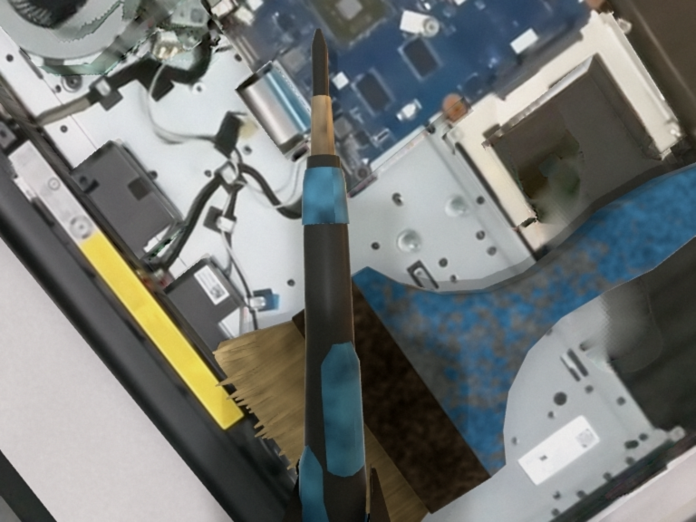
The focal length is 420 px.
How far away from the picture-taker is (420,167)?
178 millimetres

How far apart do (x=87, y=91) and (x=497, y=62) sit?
0.553 ft

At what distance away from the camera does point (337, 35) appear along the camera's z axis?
6.59 inches

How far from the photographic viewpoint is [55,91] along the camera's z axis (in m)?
0.18

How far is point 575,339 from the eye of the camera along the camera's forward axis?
0.602ft

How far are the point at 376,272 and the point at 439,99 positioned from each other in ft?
0.24

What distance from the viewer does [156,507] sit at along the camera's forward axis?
0.640 ft

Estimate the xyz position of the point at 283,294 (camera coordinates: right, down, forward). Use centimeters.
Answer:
(-2.8, 1.5, 18.3)

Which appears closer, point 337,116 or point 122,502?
point 337,116

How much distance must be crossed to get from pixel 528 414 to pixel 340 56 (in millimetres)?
172

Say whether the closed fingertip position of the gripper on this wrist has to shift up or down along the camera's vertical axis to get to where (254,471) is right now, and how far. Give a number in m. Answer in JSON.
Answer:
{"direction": "down", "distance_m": 0.034}

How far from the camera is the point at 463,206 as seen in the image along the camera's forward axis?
0.18m

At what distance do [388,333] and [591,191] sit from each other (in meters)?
0.10

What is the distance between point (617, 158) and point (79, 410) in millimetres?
261

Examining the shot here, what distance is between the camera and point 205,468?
0.18 metres

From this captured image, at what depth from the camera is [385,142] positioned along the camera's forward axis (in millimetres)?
171

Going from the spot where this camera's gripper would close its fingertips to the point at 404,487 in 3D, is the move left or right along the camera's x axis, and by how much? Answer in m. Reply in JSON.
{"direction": "right", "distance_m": 0.027}

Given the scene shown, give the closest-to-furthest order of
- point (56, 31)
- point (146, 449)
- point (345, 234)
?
point (345, 234) < point (56, 31) < point (146, 449)

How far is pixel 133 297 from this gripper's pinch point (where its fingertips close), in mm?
111

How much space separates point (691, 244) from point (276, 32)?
7.64 inches

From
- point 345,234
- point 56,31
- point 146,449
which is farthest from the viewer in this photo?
point 146,449

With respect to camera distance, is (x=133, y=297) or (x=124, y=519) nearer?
(x=133, y=297)

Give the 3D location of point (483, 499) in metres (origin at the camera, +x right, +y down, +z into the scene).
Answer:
(0.061, 0.107, 0.190)

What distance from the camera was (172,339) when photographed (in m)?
0.17

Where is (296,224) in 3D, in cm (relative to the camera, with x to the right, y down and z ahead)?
(-2.2, -1.6, 18.0)

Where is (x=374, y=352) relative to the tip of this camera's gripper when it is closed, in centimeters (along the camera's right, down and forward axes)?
(1.4, -1.8, 5.6)

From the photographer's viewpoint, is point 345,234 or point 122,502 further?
point 122,502
